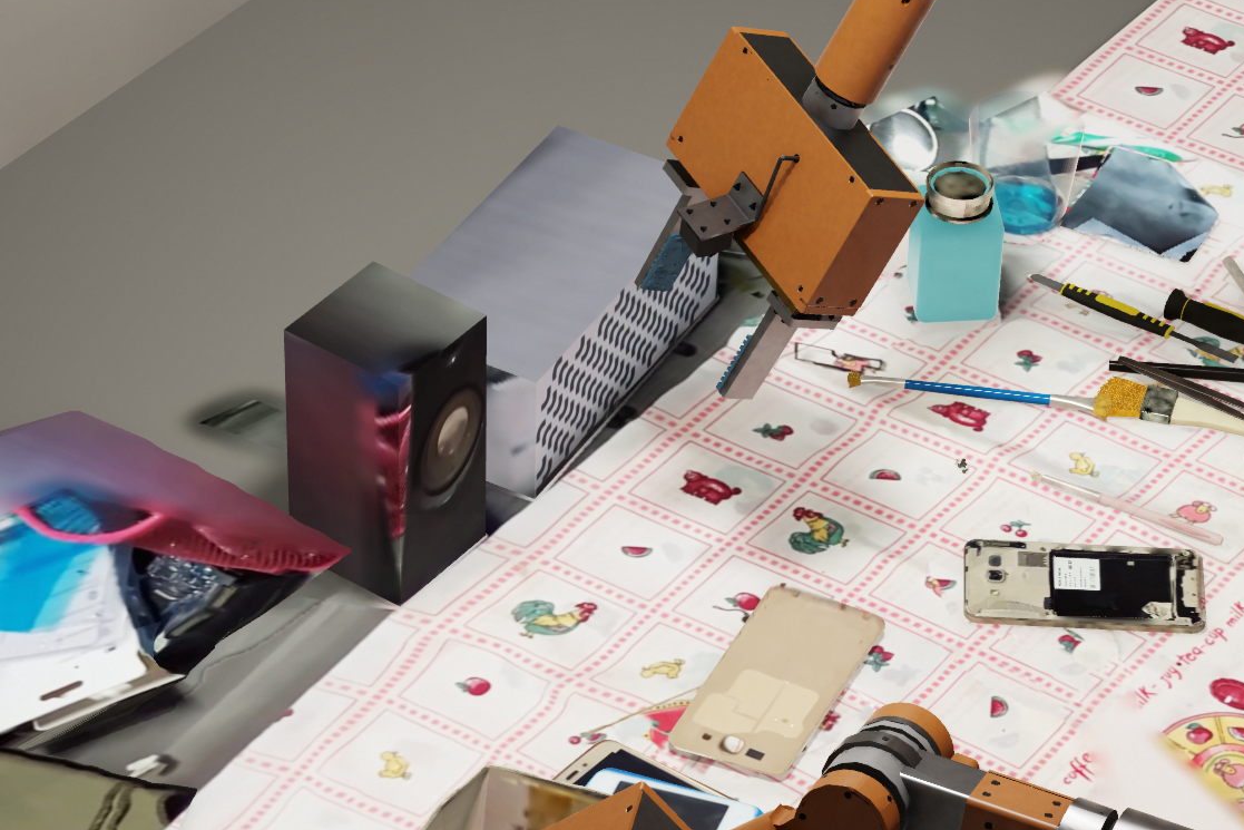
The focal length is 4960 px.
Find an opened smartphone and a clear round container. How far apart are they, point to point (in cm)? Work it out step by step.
Opened smartphone: at (1094, 585), depth ≈ 298.9 cm
Clear round container: at (1029, 174), depth ≈ 321.6 cm
Difference across the image ≈ 26.0 cm
Depth difference = 321.6 - 298.9 = 22.7 cm
Distance = √(difference across the image² + depth difference²) = √(26.0² + 22.7²) = 34.5 cm
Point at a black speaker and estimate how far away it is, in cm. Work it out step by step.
Location: (384, 465)
Edge pixels: (385, 267), (385, 599)
Size in the image = 599 - 267 = 332 px
Physical size ≈ 19.9 cm
Depth = focal length × physical size / size in the image = 4960 × 19.9 / 332 = 297.3 cm
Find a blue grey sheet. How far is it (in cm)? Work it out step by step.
Location: (1171, 223)
Edge pixels: (1089, 186), (1216, 224)
Size in the image = √((1216 - 1089)² + (224 - 186)²) = 133 px
Physical size ≈ 9.0 cm
Depth = focal length × physical size / size in the image = 4960 × 9.0 / 133 = 335.6 cm
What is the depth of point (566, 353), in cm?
301.1
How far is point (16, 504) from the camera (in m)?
2.952
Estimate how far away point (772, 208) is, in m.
2.852
